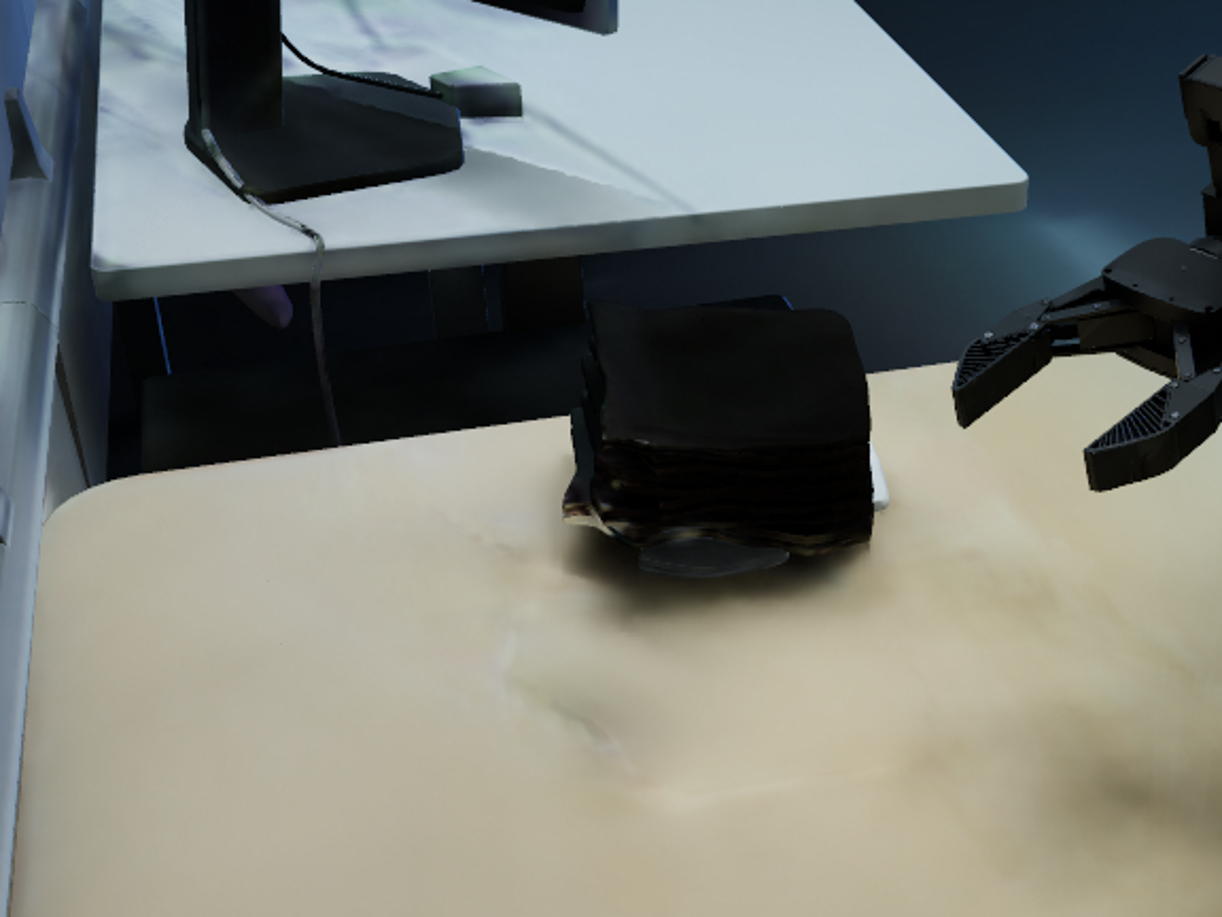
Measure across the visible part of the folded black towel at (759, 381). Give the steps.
Physical size ~ 17.0 cm
Edge pixels: (602, 376), (867, 386)
Size in pixels = sqrt((867 - 602)**2 + (386 - 376)**2) = 265 px
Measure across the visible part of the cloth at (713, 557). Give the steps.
Physical size ~ 9.7 cm
Edge pixels: (638, 557), (789, 557)
Size in pixels = 789 - 638 = 151 px
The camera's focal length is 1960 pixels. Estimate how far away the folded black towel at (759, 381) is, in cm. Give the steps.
Distance = focal length * physical size / size in pixels = 1960 * 17.0 / 265 = 125.7 cm
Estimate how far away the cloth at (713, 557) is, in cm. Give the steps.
Distance = focal length * physical size / size in pixels = 1960 * 9.7 / 151 = 125.9 cm
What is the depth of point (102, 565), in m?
1.27
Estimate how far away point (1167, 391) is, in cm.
98.5
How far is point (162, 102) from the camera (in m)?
1.87
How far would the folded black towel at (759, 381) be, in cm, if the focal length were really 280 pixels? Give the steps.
Distance = focal length * physical size / size in pixels = 280 * 17.0 / 265 = 18.0 cm
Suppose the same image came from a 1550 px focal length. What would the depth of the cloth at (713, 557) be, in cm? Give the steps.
Distance = focal length * physical size / size in pixels = 1550 * 9.7 / 151 = 99.6 cm
